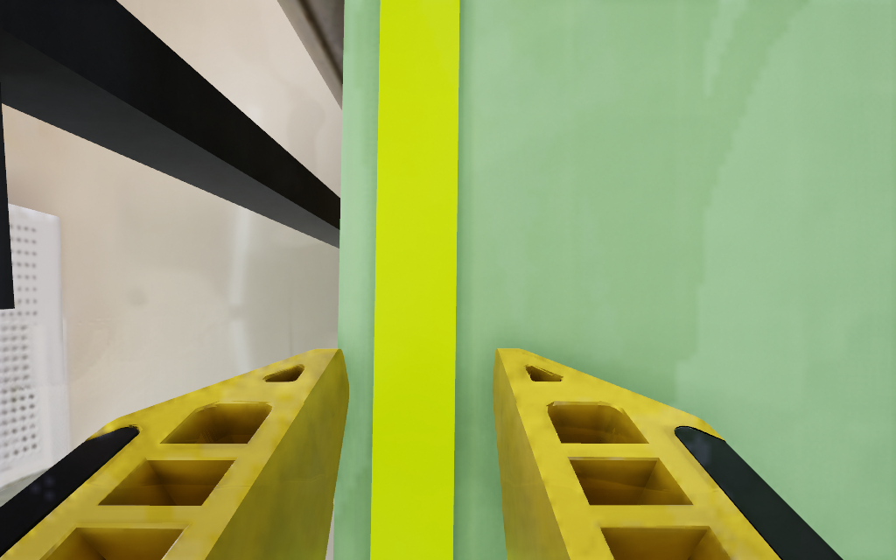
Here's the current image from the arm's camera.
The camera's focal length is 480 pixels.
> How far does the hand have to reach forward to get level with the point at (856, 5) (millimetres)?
62
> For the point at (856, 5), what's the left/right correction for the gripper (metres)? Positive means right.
+0.100
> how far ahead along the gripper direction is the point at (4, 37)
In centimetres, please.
9.5
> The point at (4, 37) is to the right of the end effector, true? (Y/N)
N
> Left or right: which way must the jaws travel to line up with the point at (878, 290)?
right
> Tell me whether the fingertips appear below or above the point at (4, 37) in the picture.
below
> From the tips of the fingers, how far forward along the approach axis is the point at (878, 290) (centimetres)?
2.0
